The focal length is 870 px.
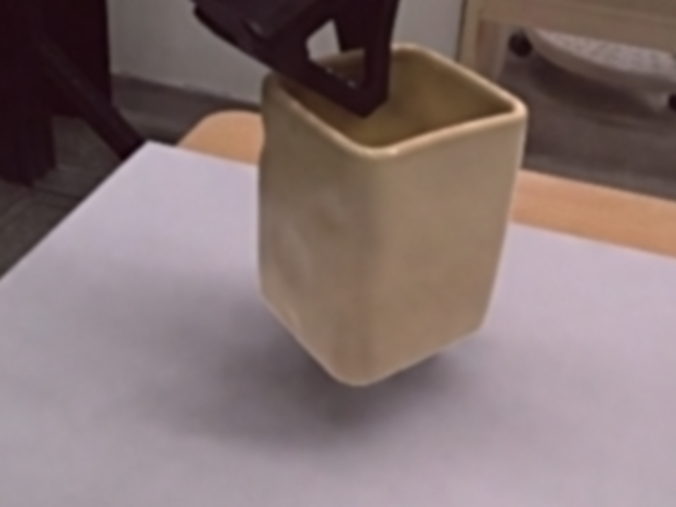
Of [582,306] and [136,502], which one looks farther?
[582,306]

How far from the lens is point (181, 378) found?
39.1 cm

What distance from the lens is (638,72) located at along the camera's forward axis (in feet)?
6.144

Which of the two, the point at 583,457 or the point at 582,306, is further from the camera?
the point at 582,306

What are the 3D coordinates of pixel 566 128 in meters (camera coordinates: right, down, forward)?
(0.510, -0.278, 1.887)

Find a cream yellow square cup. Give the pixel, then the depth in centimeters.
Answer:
(339, 223), 30.0 centimeters

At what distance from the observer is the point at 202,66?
1726mm

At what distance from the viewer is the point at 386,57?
1.120 feet

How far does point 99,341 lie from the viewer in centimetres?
40.7

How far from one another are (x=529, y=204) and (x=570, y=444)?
0.218 meters

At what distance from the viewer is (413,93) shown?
36.6 cm

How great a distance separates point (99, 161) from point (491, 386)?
141.1 centimetres

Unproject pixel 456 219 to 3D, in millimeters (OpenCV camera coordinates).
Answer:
(43, -13, 314)

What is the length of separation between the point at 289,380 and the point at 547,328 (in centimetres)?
13.0

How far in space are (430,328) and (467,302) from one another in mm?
19

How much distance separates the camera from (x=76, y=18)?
1505mm

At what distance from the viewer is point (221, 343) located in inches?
16.10
